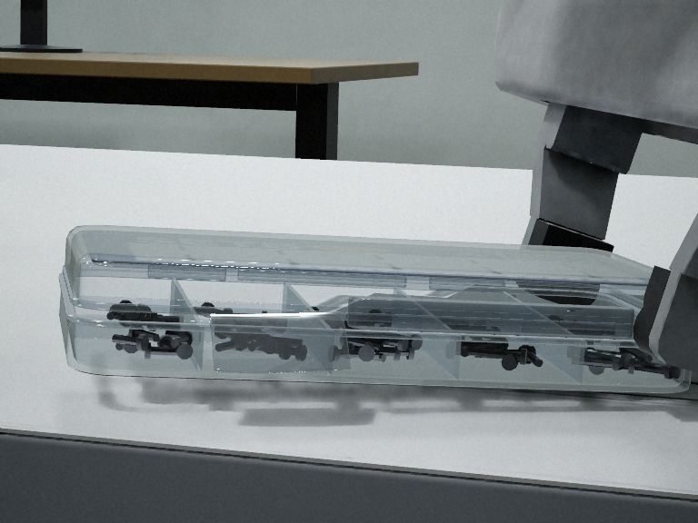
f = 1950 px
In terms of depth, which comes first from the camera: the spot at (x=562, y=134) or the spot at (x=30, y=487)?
the spot at (x=30, y=487)
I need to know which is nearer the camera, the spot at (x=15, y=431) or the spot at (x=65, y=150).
the spot at (x=15, y=431)
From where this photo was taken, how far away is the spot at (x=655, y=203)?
~0.865 m
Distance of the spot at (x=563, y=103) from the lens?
~0.475 m
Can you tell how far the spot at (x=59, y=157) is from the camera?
~1.048 m
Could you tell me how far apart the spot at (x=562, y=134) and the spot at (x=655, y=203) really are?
~0.398 m
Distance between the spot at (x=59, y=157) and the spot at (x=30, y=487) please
~0.695 m
